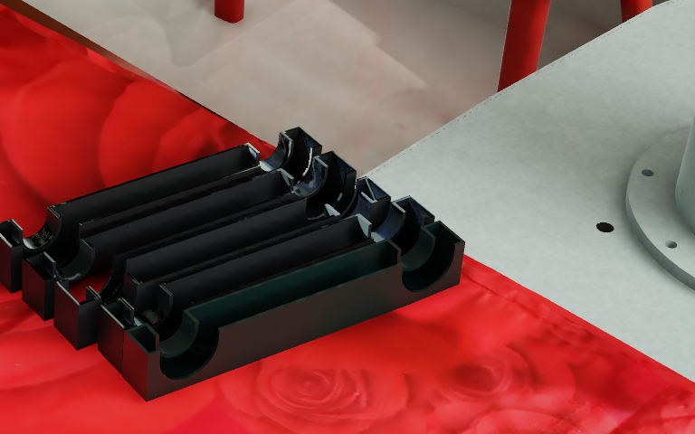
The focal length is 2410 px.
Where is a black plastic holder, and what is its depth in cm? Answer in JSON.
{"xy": [404, 278], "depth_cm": 128.4}
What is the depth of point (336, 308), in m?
1.23
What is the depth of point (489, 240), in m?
1.65
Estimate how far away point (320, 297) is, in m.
1.22
